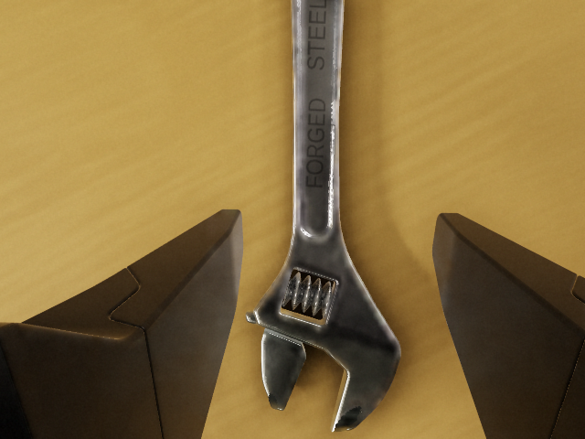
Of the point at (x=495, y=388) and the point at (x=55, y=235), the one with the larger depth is the point at (x=55, y=235).
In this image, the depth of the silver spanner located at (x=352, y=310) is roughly 13.8 centimetres.
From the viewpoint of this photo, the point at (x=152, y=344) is 6.2 centimetres away.
